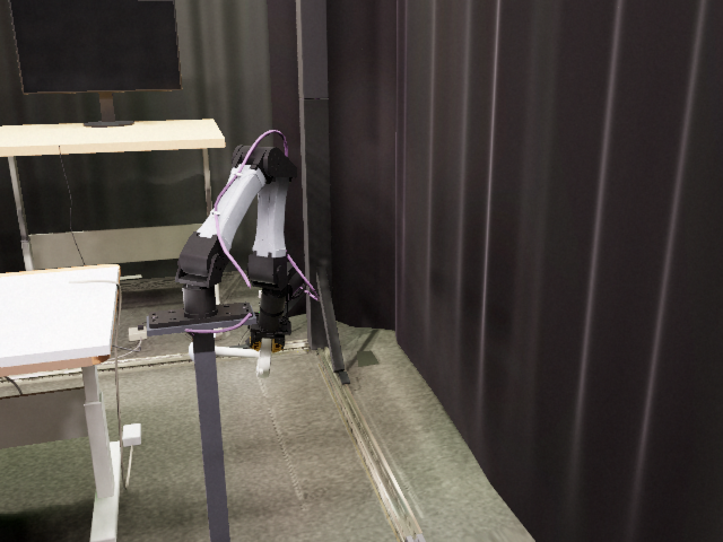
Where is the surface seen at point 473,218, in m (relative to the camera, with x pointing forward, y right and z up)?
(1.840, 0.297, 0.139)

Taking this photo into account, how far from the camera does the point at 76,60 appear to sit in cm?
270.1

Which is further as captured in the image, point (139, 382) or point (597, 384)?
point (139, 382)

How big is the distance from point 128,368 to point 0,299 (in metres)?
1.058

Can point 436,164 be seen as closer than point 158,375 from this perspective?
Yes

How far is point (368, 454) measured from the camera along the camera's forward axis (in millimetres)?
1924

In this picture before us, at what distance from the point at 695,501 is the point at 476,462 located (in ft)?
2.840

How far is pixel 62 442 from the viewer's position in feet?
6.784

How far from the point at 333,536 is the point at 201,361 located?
0.576m

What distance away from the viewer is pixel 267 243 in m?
1.551

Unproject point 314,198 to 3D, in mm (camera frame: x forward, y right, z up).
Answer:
(2439, -164, 255)

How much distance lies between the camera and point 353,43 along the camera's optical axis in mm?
2473

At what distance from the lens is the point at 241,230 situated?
11.778ft

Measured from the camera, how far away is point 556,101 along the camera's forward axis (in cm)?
134.8

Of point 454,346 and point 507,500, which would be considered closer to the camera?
point 507,500

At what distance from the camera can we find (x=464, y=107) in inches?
72.77

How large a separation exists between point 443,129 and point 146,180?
1864 millimetres
